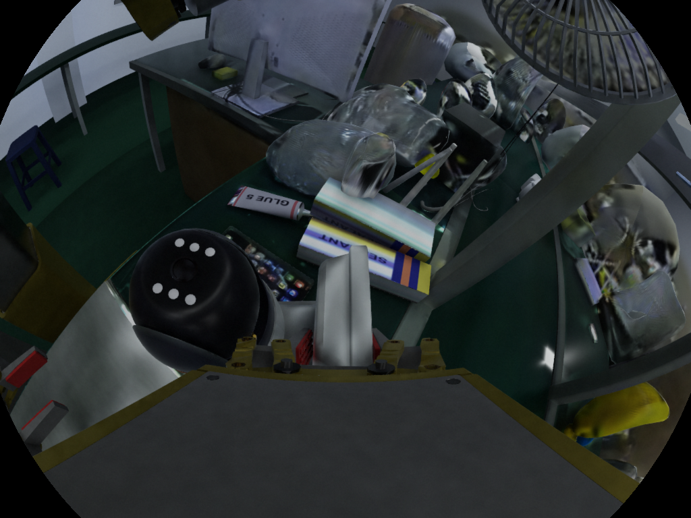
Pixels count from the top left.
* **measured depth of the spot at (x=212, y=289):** 5.3 inches
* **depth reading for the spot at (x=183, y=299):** 4.9 inches
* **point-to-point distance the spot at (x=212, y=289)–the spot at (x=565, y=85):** 9.6 inches
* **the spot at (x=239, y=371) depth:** 2.8 inches
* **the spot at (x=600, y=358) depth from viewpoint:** 21.2 inches
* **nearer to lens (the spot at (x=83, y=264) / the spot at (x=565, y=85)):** the spot at (x=565, y=85)
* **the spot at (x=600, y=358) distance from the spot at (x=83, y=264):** 92.7 inches
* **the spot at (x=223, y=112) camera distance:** 23.0 inches
